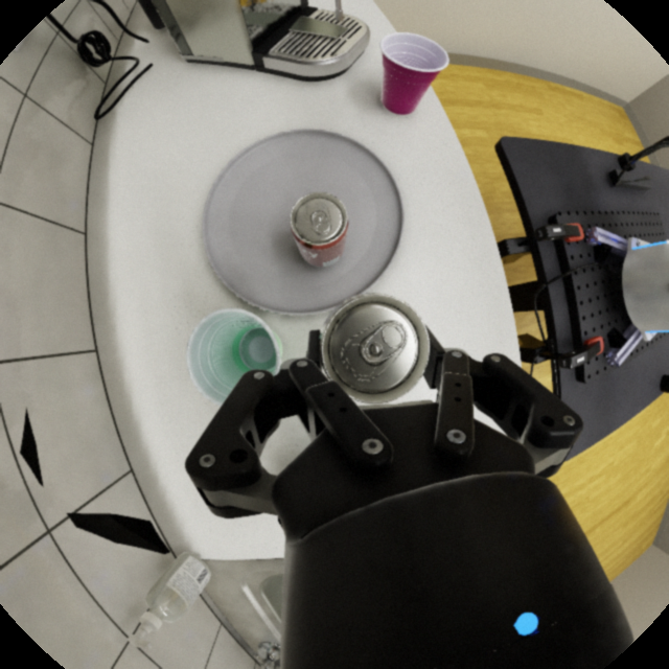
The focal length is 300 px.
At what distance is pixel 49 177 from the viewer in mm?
257

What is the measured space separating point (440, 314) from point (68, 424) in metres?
0.525

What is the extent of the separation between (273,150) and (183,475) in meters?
0.492

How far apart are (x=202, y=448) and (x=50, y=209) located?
1.590ft

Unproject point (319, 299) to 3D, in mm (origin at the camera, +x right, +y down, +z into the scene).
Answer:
(-18, -43, 358)

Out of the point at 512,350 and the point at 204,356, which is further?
the point at 512,350

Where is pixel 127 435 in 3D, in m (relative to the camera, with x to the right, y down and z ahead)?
(-0.329, 0.160, 0.370)

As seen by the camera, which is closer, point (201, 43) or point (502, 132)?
point (201, 43)

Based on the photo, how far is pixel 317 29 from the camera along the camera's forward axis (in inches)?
11.94

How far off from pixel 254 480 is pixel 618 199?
0.796 metres

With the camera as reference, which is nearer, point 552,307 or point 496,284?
point 496,284

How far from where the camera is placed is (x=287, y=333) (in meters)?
0.368

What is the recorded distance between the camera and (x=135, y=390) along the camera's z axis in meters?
0.368

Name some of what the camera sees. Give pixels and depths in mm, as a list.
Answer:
- drink can (318, 236): 260 mm
- magenta plastic cup (398, 85): 288 mm
- white soda can (385, 344): 143 mm
- clear soap bottle (168, 598): 255 mm

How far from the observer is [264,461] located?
1.221 ft

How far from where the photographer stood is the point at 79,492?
0.810 feet

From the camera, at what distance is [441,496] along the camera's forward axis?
1.65 inches

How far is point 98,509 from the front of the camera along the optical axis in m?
0.267
